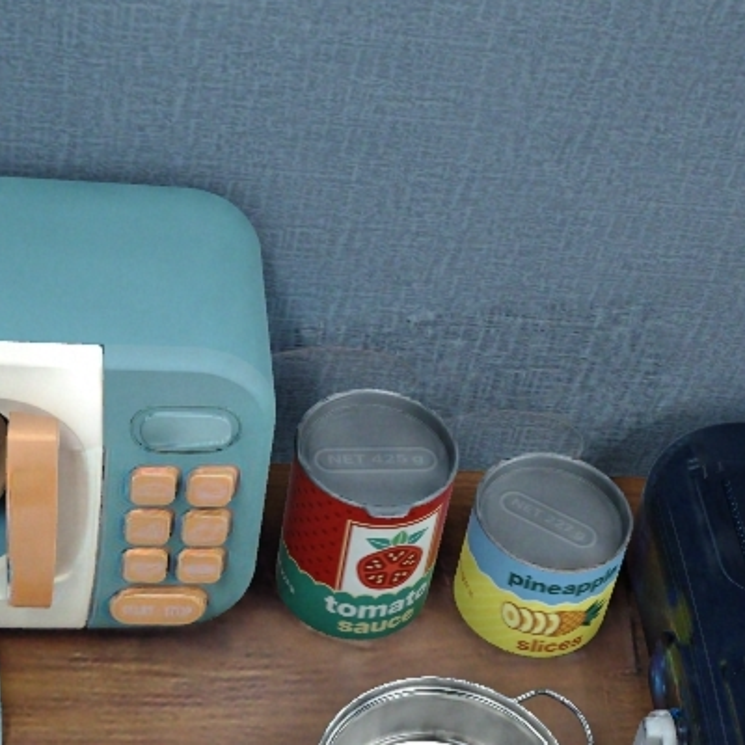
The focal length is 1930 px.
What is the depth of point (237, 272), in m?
0.74
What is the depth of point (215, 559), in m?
0.76
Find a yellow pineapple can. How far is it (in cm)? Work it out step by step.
Position in the image: (505, 604)
Endpoints: (458, 566), (605, 611)
Size in pixels = sqrt((605 - 458)^2 + (611 - 566)^2) = 154 px
Actual size: about 6.4 cm
Distance = focal length * actual size / size in pixels = 1930 * 6.4 / 154 = 80.2 cm
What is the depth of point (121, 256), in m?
0.73
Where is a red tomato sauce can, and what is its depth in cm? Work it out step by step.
Position in the image: (373, 583)
Endpoints: (281, 538), (433, 565)
Size in pixels = sqrt((433 - 281)^2 + (565 - 538)^2) = 154 px
Actual size: about 6.4 cm
Distance = focal length * actual size / size in pixels = 1930 * 6.4 / 154 = 80.2 cm
